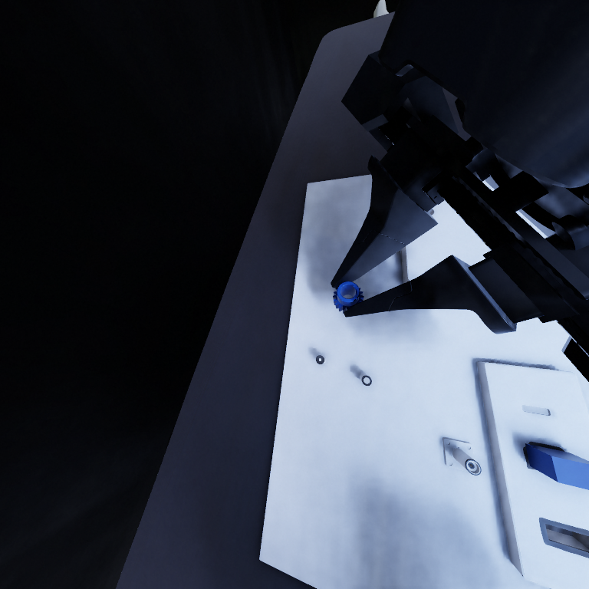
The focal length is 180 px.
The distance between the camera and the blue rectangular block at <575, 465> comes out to ten centimetres.
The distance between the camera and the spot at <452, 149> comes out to eight centimetres.
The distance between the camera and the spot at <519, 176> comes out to seven centimetres.
